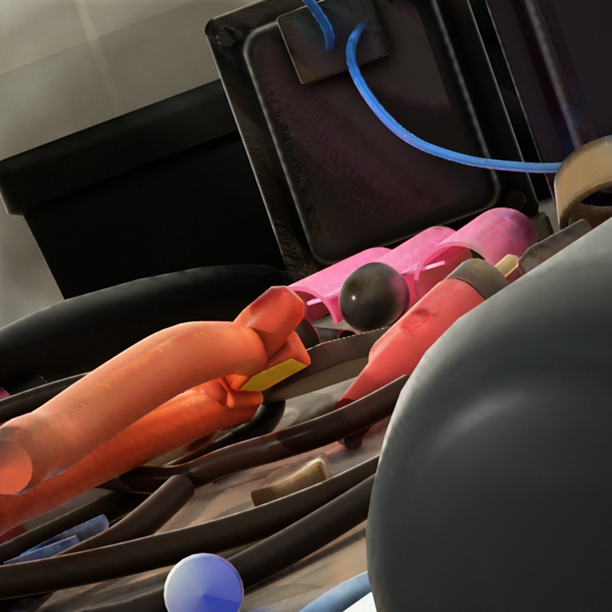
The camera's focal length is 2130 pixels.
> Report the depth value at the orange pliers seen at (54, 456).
Its depth is about 0.406 m.
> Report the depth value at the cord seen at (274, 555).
Its depth is about 0.377 m.
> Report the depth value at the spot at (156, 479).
Its depth is about 0.497 m.
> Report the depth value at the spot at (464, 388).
Its depth is about 0.198 m.
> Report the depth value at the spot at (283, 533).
Its depth is about 0.380 m.
